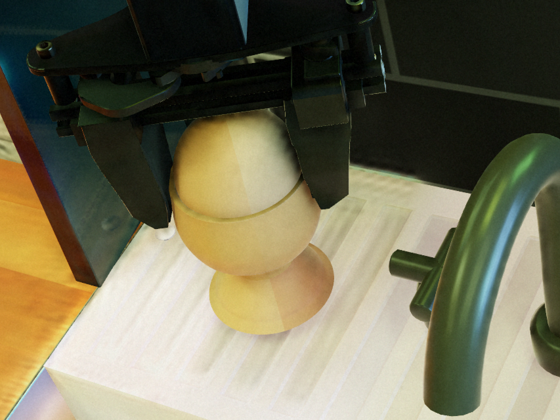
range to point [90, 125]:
37.7 cm
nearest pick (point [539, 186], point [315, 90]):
Point [539, 186]
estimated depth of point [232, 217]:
39.0 cm
